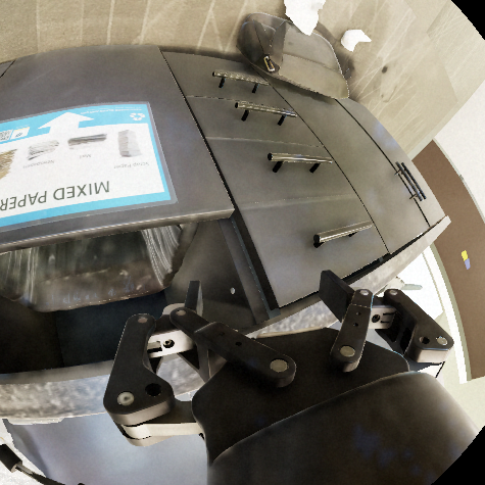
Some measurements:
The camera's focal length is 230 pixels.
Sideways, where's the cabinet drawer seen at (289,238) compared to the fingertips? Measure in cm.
7 centimeters to the right, approximately.

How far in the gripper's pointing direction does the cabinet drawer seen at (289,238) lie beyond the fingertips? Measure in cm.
13 centimeters along the approach axis.

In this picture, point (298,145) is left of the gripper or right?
I'm going with right.

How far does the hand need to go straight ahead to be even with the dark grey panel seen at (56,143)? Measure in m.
About 0.13 meters along the axis.

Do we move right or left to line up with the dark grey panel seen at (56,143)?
Left, that's it.

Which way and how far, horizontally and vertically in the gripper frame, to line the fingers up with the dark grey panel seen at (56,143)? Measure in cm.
The gripper should go 26 centimeters to the left and 14 centimeters up.

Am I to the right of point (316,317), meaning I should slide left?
No

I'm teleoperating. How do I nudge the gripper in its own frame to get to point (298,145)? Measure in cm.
Using the gripper's own axes, the move from the fingertips to point (298,145) is 15 centimeters to the right, 15 centimeters up and 31 centimeters forward.

